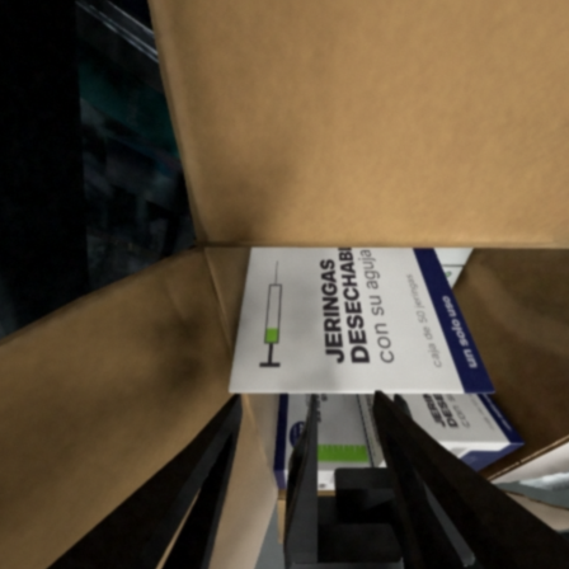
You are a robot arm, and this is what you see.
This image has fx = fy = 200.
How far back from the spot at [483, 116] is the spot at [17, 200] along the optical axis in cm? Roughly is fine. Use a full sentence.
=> Compared with the spot at [483, 116], the spot at [17, 200] is farther from the lens by 7 centimeters.
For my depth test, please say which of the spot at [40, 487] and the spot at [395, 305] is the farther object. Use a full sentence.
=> Between the spot at [395, 305] and the spot at [40, 487], the one that lies farther from the camera is the spot at [395, 305].
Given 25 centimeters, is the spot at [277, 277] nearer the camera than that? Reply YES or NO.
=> YES.
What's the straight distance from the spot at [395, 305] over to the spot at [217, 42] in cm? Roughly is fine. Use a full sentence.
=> Between the spot at [395, 305] and the spot at [217, 42], the distance is 18 centimeters.
